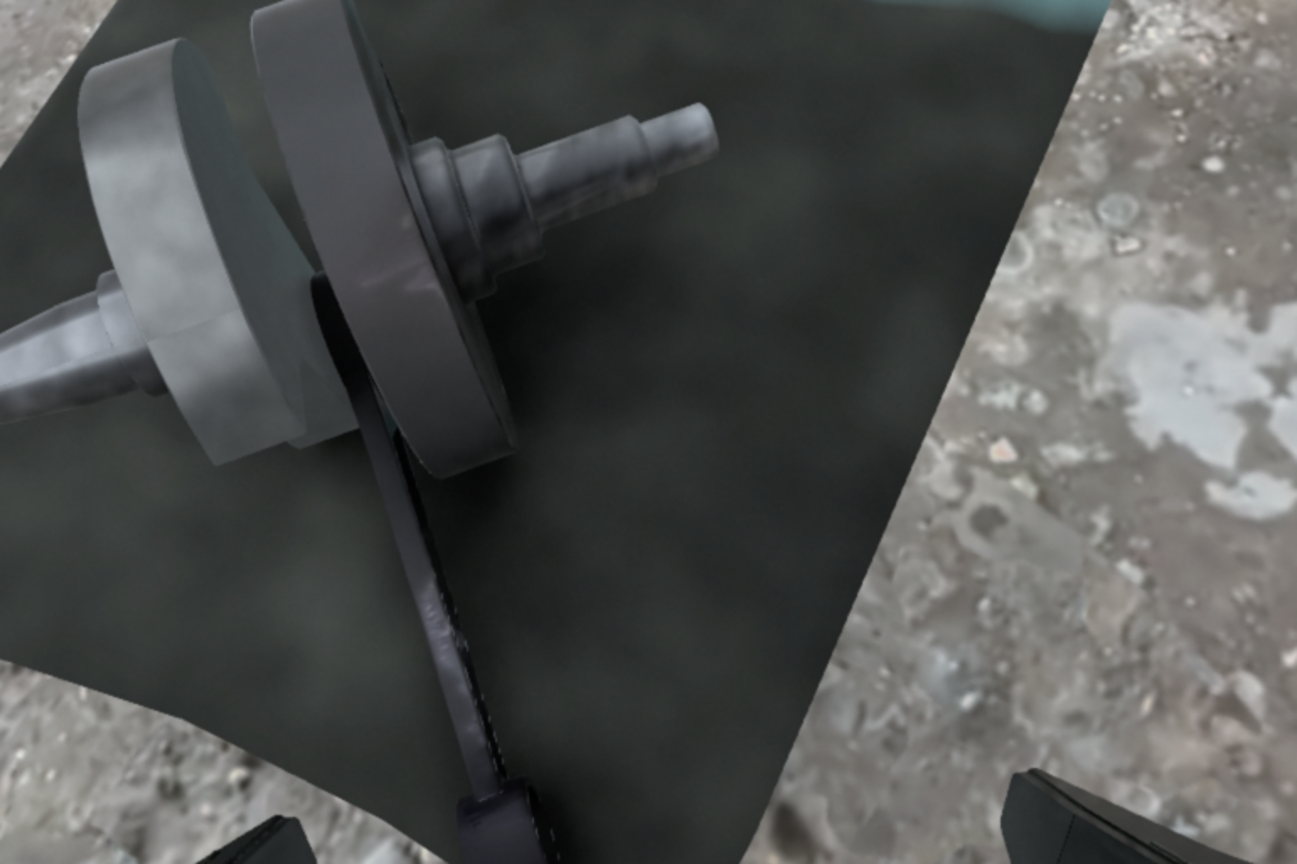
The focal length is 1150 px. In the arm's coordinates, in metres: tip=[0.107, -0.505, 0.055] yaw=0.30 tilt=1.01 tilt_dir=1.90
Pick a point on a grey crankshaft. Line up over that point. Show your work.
Grey crankshaft: pixel (172, 325)
Going straight down, the gripper lands at: (681, 811)
Error right in the picture ≈ -0.074 m
Error up in the picture ≈ 0.077 m
Picture right, in the arm's axes = (cos(yaw), sin(yaw)) = (cos(0.30), sin(0.30)) = (0.955, 0.296)
Picture up, in the arm's axes = (-sin(yaw), cos(yaw)) = (-0.296, 0.955)
Move = error right * picture right + error up * picture up = -0.074 * (0.955, 0.296) + 0.077 * (-0.296, 0.955) = (-0.093, 0.052) m
Target = tip + move = (0.107, -0.505) + (-0.093, 0.052) = (0.014, -0.453) m
Distance to move = sqrt((-0.093)^2 + 0.052^2) = 0.107 m
Lined up to begin with (within 0.02 m)? 0.107 >= 0.02, so no
